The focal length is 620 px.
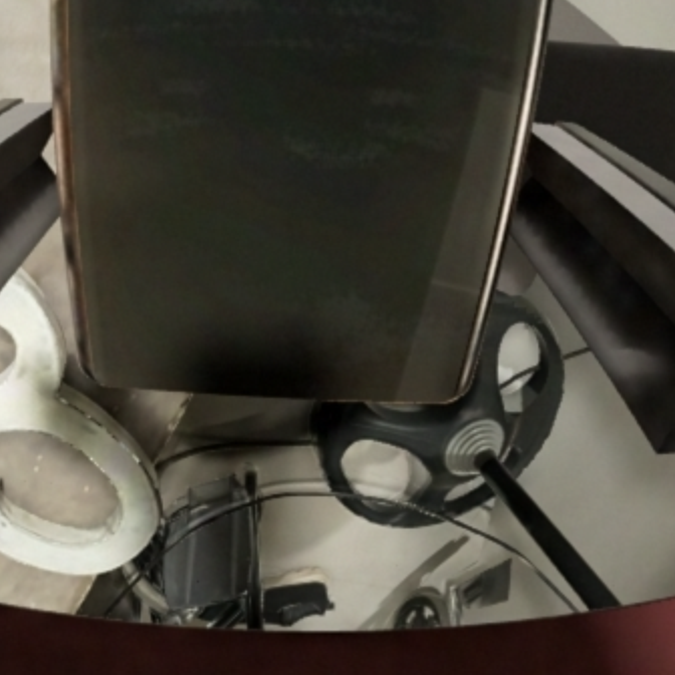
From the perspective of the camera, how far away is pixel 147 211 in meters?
0.095

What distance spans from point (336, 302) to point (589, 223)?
0.045m

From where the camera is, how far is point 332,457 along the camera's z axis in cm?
96.0

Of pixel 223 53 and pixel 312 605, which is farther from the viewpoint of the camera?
pixel 312 605

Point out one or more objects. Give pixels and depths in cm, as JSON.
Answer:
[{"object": "black phone", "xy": [360, 65], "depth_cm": 8.5}]

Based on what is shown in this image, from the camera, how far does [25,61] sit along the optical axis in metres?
0.182

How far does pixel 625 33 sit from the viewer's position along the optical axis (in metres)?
0.835

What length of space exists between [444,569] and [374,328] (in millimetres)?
1256

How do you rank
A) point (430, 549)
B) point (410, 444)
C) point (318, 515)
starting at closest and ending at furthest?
point (410, 444), point (318, 515), point (430, 549)

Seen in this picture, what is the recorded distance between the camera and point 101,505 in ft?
0.889

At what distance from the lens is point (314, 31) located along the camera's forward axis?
82 mm

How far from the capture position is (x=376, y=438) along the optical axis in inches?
37.53

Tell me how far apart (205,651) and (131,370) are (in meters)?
0.099

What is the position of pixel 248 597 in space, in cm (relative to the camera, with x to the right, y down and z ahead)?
(-11.2, 34.0, 75.4)

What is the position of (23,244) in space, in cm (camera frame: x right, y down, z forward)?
(-4.6, -1.3, 8.2)

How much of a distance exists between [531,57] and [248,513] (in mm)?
832

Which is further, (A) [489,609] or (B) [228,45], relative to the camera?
(A) [489,609]

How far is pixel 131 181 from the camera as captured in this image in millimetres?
92
